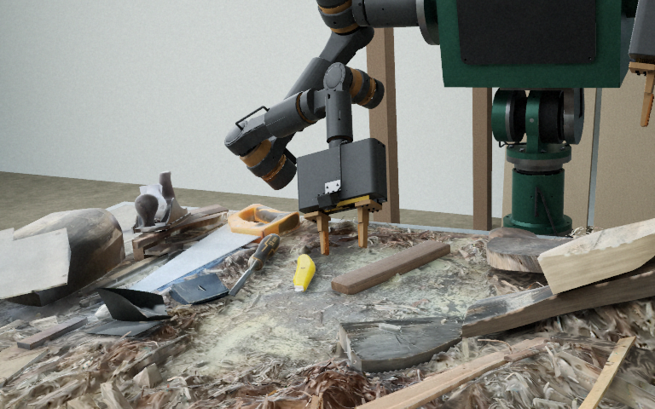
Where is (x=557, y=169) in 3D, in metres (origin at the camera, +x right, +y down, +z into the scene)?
(0.448, -0.067, 1.459)

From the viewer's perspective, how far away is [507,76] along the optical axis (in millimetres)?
1361

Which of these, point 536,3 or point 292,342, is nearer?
point 292,342

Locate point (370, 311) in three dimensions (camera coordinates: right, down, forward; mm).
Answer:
(63, 156, 1089)

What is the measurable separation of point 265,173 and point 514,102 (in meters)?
0.497

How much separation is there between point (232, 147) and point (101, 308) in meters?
0.453

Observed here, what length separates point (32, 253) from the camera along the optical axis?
1.213 m

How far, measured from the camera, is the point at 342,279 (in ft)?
3.842

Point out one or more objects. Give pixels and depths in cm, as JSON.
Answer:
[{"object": "black folded sheet", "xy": [121, 308], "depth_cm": 104.1}, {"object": "brown wood strip", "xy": [416, 253], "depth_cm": 126.9}, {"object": "pale wood block", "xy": [589, 261], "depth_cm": 87.9}, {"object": "pale grey flat slab", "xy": [22, 274], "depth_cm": 115.1}, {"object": "long tan wood strip", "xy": [421, 393], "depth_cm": 75.5}, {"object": "yellow utility knife", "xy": [305, 266], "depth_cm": 123.9}]

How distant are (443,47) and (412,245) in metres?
0.375

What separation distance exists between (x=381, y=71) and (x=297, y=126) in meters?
1.305

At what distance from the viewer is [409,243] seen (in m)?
1.363

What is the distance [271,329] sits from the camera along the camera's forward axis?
1.048 m

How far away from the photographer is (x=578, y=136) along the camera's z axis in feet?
4.690

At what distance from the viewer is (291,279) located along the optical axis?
1235 mm

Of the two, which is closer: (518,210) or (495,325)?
(495,325)

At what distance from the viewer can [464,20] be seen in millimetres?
1347

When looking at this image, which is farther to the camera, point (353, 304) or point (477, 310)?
point (353, 304)
